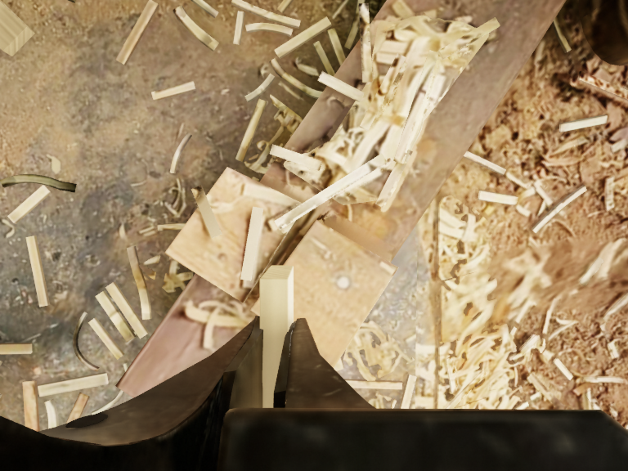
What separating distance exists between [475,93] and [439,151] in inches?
1.36

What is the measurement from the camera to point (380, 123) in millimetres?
185

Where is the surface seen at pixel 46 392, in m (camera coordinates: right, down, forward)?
(-0.196, 0.115, 0.293)

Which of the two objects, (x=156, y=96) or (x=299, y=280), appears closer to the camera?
(x=299, y=280)

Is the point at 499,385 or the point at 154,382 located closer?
the point at 154,382

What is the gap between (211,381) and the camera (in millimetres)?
76

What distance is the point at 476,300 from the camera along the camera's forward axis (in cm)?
33.3

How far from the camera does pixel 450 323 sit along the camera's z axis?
32.0cm

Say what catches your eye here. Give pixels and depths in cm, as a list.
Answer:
- wood shavings [423,83]: 18.1 cm

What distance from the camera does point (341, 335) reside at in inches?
6.76

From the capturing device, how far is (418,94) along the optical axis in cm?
18.0

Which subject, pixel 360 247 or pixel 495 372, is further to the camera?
pixel 495 372

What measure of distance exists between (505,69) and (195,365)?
0.200 m

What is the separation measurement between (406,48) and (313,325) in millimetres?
135

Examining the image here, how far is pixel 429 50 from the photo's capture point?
0.594ft

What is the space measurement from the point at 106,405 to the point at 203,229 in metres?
0.202

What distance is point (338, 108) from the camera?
0.640 feet

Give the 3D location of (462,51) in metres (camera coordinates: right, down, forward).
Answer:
(0.071, -0.088, 0.191)
